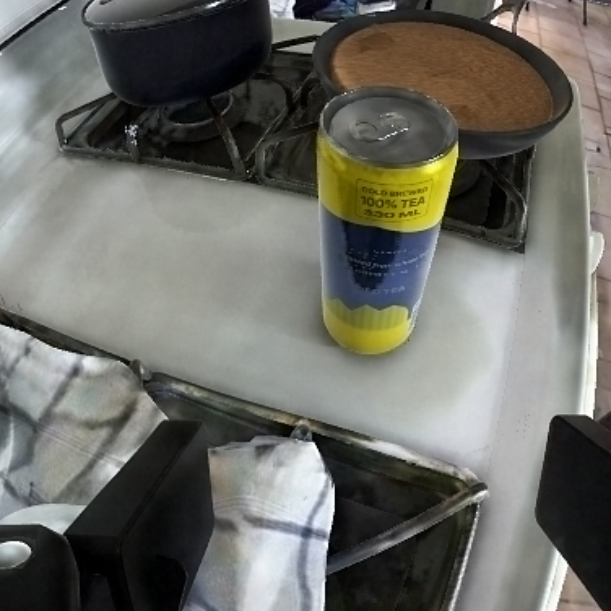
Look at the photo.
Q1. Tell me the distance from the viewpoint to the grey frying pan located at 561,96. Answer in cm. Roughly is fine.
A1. Its depth is about 32 cm.

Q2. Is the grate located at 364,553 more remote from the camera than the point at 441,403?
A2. No

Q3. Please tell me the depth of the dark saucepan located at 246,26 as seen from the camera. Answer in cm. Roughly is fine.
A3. About 34 cm.

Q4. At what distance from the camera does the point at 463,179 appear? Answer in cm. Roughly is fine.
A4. 39 cm from the camera.

